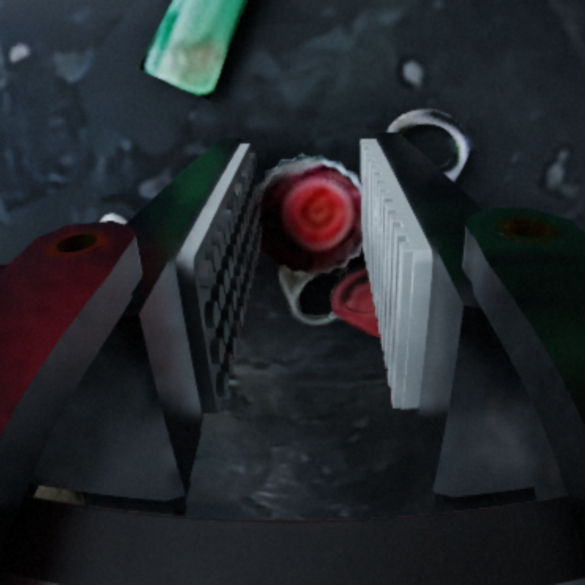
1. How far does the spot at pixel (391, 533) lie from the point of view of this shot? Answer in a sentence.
The photo places the spot at pixel (391, 533) at a depth of 2.3 cm.
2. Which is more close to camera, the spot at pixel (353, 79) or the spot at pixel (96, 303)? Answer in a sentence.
Of the spot at pixel (353, 79) and the spot at pixel (96, 303), the one in front from the camera's view is the spot at pixel (96, 303).
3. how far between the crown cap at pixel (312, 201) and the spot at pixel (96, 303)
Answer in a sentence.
Between the crown cap at pixel (312, 201) and the spot at pixel (96, 303), the distance is 7.5 cm.
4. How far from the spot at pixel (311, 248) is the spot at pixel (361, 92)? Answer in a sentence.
The distance of the spot at pixel (361, 92) from the spot at pixel (311, 248) is about 3.6 cm.
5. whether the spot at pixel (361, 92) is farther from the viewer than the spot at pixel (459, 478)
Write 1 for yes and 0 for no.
1
